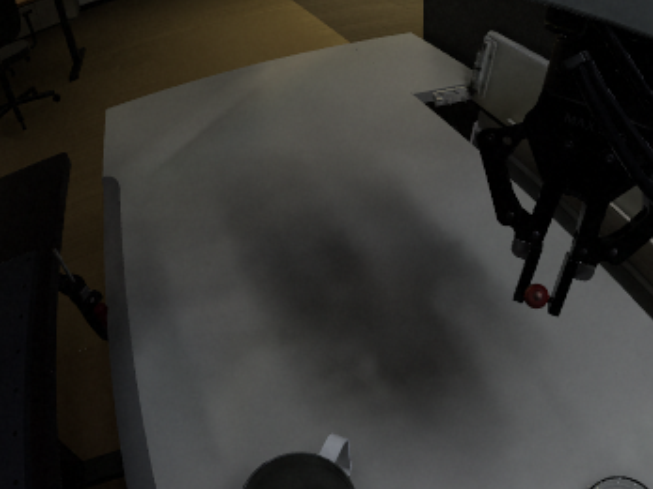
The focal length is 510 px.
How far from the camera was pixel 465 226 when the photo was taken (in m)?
0.640

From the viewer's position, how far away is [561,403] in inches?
17.24

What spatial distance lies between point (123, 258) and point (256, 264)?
20.0 centimetres

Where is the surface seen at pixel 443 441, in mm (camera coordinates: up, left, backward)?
(-179, -105, -429)

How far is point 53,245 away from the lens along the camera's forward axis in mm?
594

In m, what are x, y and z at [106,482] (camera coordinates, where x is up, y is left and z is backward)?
(-0.609, 0.591, -1.147)

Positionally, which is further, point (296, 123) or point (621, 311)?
point (296, 123)

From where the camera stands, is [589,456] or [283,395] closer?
[589,456]

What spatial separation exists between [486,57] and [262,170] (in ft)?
1.613

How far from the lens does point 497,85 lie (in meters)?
0.902

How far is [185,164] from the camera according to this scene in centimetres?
82.7

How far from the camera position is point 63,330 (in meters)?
1.561

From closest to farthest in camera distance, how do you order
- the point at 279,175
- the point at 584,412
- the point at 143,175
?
the point at 584,412 < the point at 279,175 < the point at 143,175

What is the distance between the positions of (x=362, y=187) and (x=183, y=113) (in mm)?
461

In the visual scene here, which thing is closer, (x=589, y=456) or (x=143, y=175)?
(x=589, y=456)

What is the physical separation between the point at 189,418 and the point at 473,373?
0.289 m

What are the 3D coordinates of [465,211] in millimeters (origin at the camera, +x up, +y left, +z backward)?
(45, -186, -663)

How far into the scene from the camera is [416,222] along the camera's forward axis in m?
0.655

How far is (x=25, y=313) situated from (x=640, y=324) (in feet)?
2.257

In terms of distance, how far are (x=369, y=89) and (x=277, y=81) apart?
0.671 ft

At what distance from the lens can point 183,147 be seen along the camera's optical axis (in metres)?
0.872

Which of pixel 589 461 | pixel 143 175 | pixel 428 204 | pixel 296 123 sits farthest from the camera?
pixel 296 123

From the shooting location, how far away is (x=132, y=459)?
44.9cm
